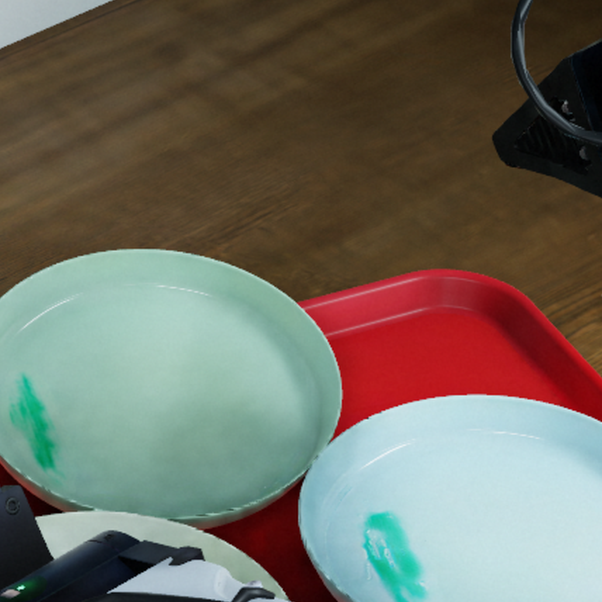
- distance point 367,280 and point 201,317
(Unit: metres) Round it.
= 0.1
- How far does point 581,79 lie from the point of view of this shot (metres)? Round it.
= 1.3
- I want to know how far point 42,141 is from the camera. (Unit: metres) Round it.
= 1.7
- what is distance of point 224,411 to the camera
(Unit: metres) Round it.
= 1.4
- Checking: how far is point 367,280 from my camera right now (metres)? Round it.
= 1.6
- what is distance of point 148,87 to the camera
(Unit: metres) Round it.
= 1.7
